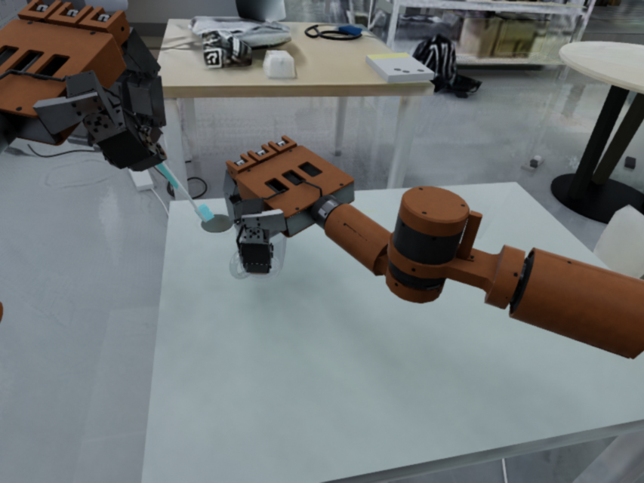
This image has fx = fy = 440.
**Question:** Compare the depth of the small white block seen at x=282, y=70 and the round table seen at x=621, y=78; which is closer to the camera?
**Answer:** small white block

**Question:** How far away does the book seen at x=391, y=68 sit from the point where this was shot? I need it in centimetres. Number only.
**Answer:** 168.3

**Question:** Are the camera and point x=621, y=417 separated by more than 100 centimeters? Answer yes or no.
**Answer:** no

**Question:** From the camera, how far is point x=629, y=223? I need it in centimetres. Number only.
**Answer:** 142.6

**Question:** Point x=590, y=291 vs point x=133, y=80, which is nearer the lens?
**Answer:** point x=590, y=291

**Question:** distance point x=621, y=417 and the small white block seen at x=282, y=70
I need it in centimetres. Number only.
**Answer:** 140.4

